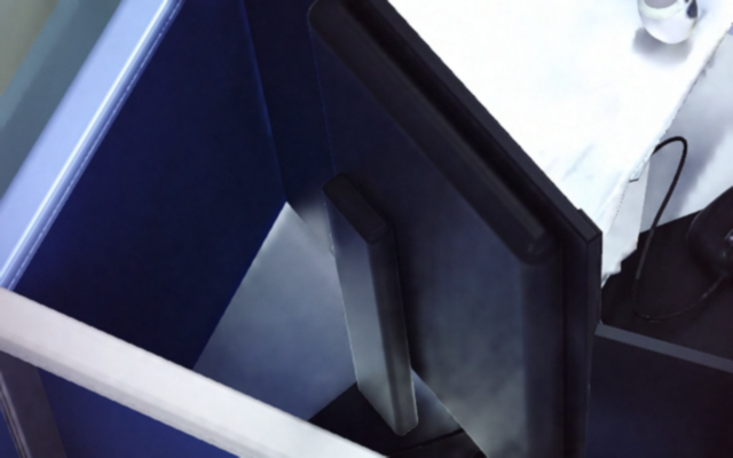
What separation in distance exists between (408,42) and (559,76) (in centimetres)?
50.3

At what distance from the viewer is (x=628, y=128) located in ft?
7.04

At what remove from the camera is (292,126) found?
2.08 metres

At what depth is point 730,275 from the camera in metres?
2.23

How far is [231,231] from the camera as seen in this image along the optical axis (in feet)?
7.15

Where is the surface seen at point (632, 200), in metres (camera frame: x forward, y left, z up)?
(2.215, -0.202, 0.021)

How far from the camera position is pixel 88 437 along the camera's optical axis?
193.1 cm

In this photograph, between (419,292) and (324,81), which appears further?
(419,292)

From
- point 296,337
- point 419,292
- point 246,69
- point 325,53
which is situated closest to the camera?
point 325,53

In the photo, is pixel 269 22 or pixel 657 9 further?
pixel 657 9

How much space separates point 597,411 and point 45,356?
338 mm

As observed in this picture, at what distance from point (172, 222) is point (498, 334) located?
0.32 metres

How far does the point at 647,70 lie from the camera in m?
2.17

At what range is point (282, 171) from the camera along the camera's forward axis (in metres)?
2.20

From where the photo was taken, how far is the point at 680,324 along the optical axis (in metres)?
2.22

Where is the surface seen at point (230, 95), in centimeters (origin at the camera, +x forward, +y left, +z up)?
(204.2, 9.5, 9.4)

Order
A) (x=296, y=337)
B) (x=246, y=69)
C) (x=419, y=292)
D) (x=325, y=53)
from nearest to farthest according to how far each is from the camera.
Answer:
(x=325, y=53), (x=419, y=292), (x=246, y=69), (x=296, y=337)

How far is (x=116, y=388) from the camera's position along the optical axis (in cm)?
172.6

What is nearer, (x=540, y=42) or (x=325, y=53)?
(x=325, y=53)

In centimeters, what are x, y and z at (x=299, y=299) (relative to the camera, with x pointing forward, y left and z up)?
(224.9, 5.2, -5.4)

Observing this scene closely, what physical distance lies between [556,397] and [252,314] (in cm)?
44.2

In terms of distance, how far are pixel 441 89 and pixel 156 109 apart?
29.0cm

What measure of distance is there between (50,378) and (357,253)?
0.21 meters
